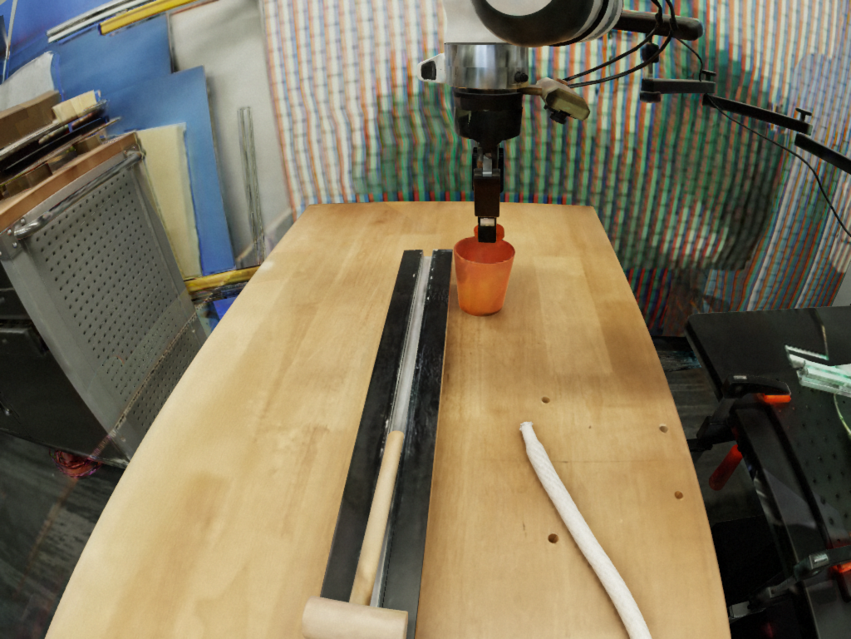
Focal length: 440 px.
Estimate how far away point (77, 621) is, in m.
0.251
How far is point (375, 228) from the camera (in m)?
0.801
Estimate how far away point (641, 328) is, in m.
0.539
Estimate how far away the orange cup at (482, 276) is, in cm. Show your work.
Physical size ≈ 6.8 cm
Opposite edges: (456, 274), (509, 280)
Size in pixels = √((509 − 456)² + (280 − 274)²) = 53 px
Depth = focal length × physical size / size in pixels = 440 × 6.8 / 53 = 56.5 cm
